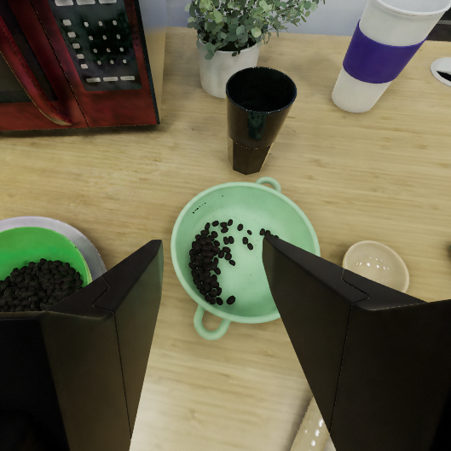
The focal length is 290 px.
the white cup @ (x=407, y=12) side relative to gripper (left/right)	Right
TCP-closest the green bowl @ (x=26, y=242) or the green plant @ (x=230, y=38)	The green bowl
gripper tip distance to the black cup @ (x=252, y=95)	30 cm
hand lateral shift for the mint-green container @ (x=258, y=299)	7 cm to the right
the spot at (x=147, y=205) lateral side vs the fingertips	Left
